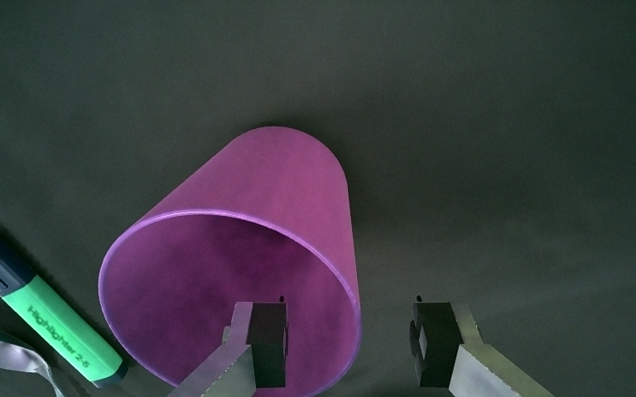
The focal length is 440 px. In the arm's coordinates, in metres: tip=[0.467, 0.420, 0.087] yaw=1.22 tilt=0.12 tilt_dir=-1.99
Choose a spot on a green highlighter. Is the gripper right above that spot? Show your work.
Green highlighter: at (73, 348)
Spot straight below the gripper: (351, 296)
Error right in the image ~ -0.158 m
Error up in the image ~ -0.105 m
Image right, in the arm's axes = (cos(yaw), sin(yaw)) = (cos(1.22), sin(1.22)) = (0.344, 0.939)
Image up, in the arm's axes = (-sin(yaw), cos(yaw)) = (-0.939, 0.344)
Move = error right * image right + error up * image up = -0.158 * (0.344, 0.939) + (-0.105) * (-0.939, 0.344) = (0.044, -0.184) m
New position = tip + move = (0.467, 0.420) + (0.044, -0.184) = (0.511, 0.236) m
Length of the move = sqrt(0.044**2 + (-0.184)**2) = 0.189 m
Lined up (within 0.02 m)? 0.189 >= 0.02, so no
